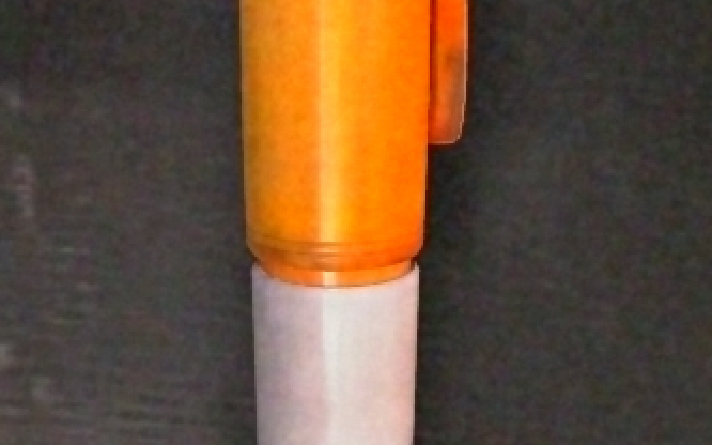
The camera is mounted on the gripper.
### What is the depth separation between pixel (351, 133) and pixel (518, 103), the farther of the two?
Pixel (518, 103) is 40 millimetres farther back.

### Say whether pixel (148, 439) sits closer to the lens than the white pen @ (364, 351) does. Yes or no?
no

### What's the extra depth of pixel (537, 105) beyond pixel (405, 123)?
Just about 38 millimetres.

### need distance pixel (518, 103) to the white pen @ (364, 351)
Around 43 millimetres.

